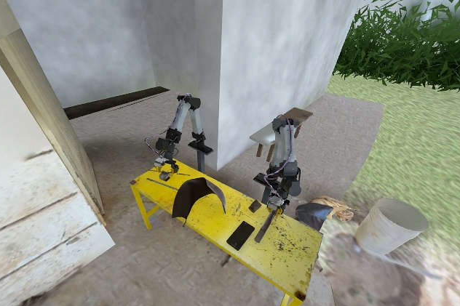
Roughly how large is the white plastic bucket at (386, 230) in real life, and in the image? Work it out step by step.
Real size ≈ 48.7 cm
Opposite edges: (375, 252), (409, 204)
Size in pixels = √((409 - 375)² + (252 - 204)²) = 59 px
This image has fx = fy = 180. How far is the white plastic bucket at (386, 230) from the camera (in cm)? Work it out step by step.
Depth = focal length · real size / size in pixels = 180 · 48.7 / 59 = 148.6 cm
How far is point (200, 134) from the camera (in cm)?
133.3
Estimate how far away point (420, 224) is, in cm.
143.5
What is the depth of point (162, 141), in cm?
104.3
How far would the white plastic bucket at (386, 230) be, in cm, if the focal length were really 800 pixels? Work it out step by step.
Depth = focal length · real size / size in pixels = 800 · 48.7 / 59 = 660.3 cm
